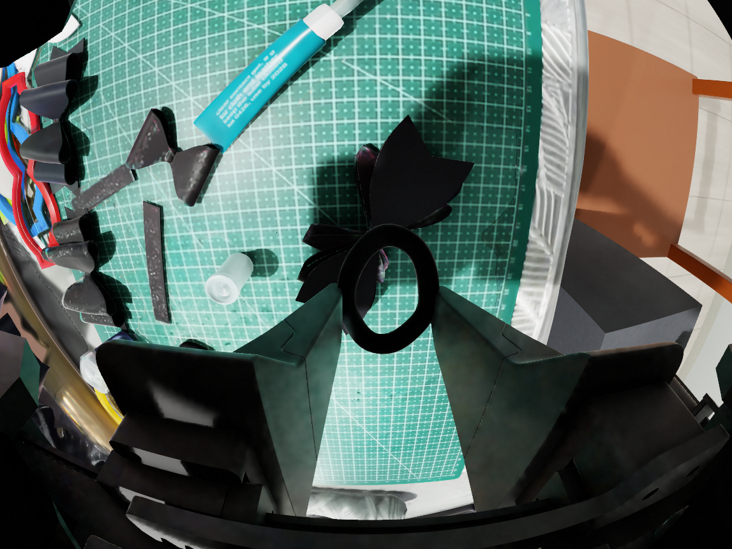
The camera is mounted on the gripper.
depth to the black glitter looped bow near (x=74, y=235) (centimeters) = 14.7
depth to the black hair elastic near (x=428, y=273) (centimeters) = 10.1
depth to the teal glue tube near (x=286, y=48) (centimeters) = 11.2
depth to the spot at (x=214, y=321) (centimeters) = 18.7
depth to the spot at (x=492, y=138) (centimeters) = 14.2
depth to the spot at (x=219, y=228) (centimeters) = 16.1
